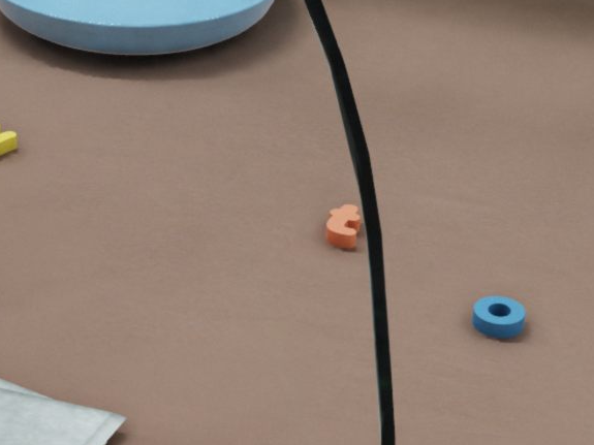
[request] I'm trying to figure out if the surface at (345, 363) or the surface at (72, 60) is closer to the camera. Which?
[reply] the surface at (345, 363)
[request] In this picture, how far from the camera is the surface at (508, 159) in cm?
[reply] 104.2cm
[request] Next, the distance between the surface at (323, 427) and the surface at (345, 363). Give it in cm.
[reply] 5.1cm
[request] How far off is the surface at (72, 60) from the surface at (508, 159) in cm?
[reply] 27.7cm
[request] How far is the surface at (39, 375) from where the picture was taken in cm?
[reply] 84.4cm
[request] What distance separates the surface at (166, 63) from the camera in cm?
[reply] 112.7cm
